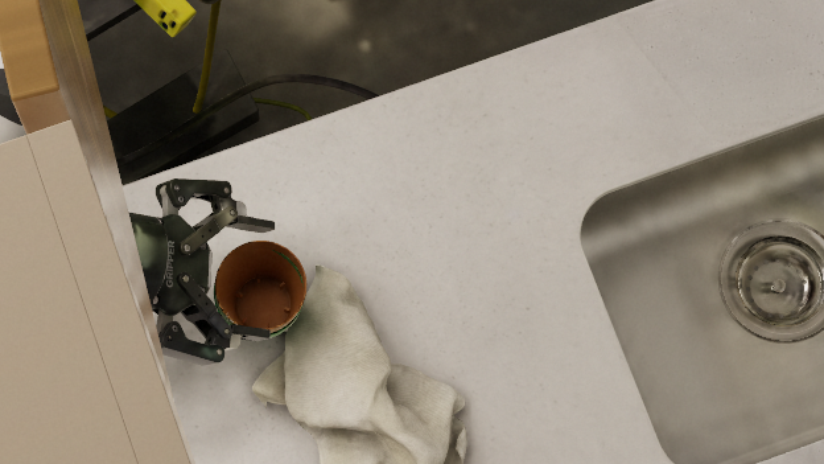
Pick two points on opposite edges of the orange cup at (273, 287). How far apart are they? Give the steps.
Actual size: about 7.7 cm
Edge pixels: (216, 274), (306, 295)
Size in pixels = sqrt((306 - 216)^2 + (295 - 274)^2) = 92 px
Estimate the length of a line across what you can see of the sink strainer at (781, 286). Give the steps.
Actual size: about 7.8 cm
Edge pixels: (781, 242), (781, 324)
Size in pixels = 324 - 242 = 82 px
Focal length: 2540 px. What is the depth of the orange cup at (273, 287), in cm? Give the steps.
Distance from the camera = focal length * actual size / size in pixels = 2540 * 7.7 / 92 = 212.6 cm
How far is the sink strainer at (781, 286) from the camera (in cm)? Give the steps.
Distance from the camera = focal length * actual size / size in pixels = 2540 * 7.8 / 82 = 241.6 cm
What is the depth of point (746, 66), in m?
2.27
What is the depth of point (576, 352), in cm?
220.4
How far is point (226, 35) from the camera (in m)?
3.20
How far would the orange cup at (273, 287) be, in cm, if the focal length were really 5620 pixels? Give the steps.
Distance from the camera = focal length * actual size / size in pixels = 5620 * 7.7 / 92 = 470.4 cm
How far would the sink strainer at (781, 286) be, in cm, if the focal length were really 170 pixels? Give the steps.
Distance from the camera = focal length * actual size / size in pixels = 170 * 7.8 / 82 = 16.2 cm
